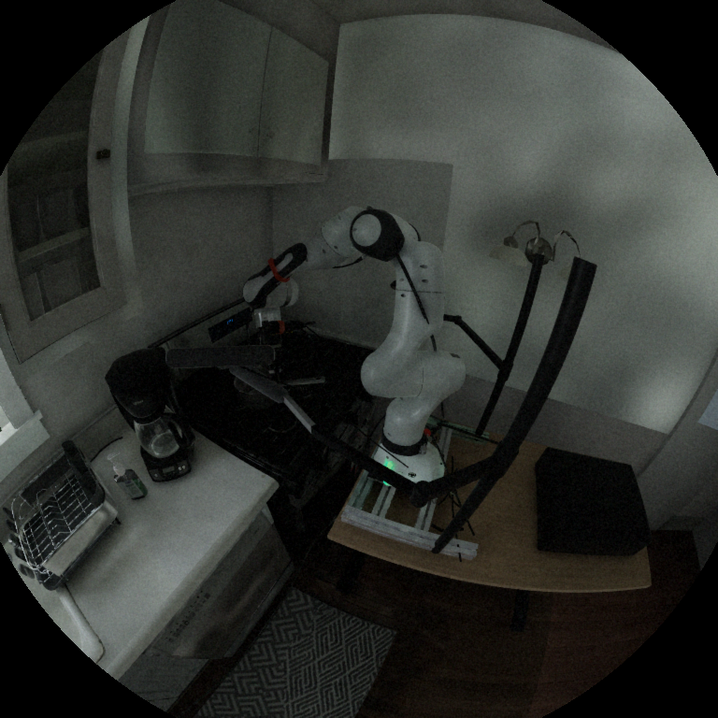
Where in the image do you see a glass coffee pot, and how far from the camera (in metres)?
(162, 439), 0.623 metres

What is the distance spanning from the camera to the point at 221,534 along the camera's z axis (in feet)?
1.781

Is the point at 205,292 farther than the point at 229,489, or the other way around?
the point at 205,292

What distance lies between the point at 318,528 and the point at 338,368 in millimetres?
739

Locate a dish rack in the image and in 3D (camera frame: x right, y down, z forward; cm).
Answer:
(93, 521), at (-66.0, 40.3, 37.2)

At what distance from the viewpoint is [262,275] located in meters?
0.700

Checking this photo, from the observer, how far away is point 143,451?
2.173ft

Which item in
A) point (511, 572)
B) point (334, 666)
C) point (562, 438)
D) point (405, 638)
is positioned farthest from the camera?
point (562, 438)

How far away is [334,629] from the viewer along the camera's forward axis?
2.898 feet

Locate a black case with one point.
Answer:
[587,518]

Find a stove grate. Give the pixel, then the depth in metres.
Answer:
(354, 386), 1.062 metres

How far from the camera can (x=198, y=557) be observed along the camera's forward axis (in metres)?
0.473

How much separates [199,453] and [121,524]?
0.356 metres

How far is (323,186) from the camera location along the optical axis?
1094 millimetres

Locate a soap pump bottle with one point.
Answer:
(126, 476)

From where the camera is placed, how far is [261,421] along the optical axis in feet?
3.114

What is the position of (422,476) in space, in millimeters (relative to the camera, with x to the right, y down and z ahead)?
(179, 334, 728)

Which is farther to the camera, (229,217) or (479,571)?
(229,217)

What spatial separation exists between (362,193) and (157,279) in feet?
2.944

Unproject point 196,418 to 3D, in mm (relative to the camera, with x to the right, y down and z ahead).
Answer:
(-567, 208, 842)

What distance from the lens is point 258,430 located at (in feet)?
2.981

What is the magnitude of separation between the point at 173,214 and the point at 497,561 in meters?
1.537
